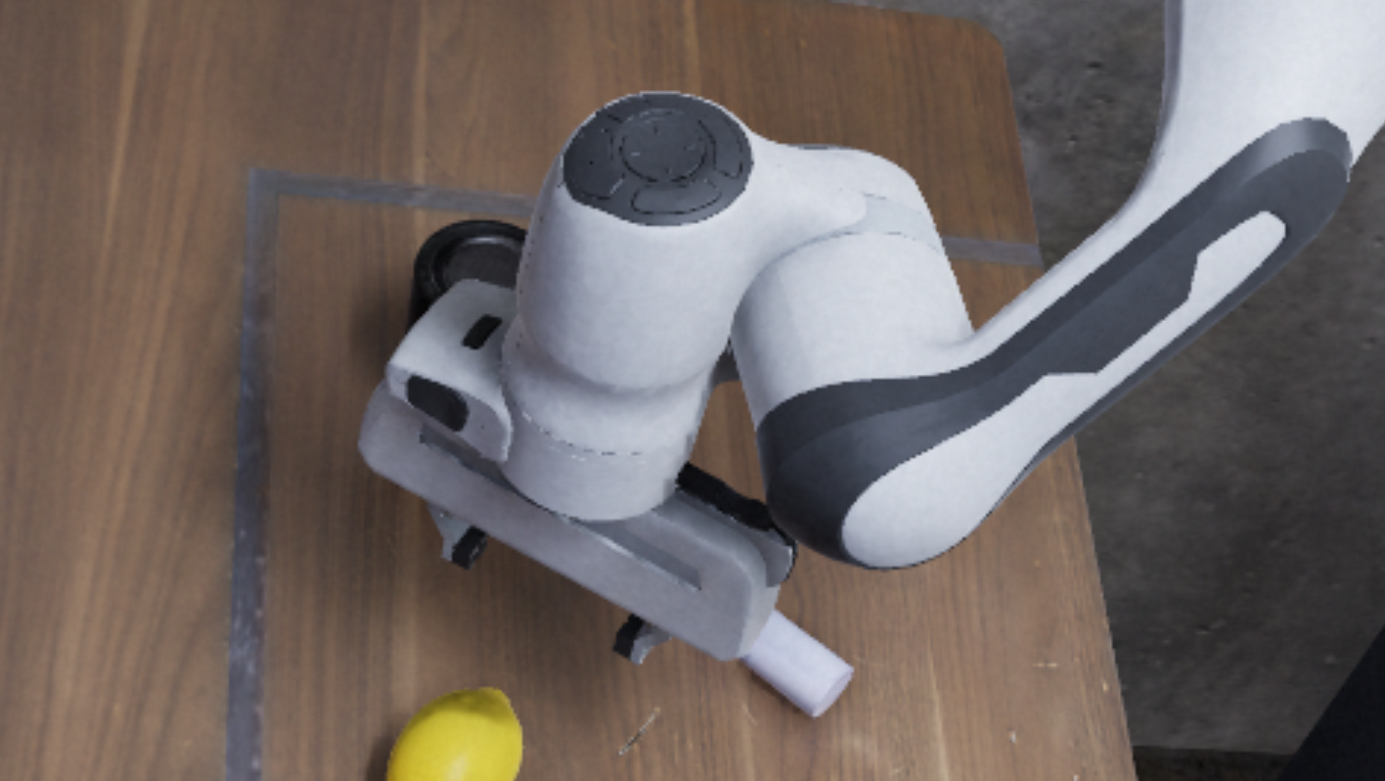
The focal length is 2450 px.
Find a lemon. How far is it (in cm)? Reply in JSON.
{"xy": [465, 779], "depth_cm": 117.3}
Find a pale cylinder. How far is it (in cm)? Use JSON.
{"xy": [773, 659], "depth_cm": 129.4}
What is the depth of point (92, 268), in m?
1.368
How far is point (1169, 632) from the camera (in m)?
2.301
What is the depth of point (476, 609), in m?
1.297
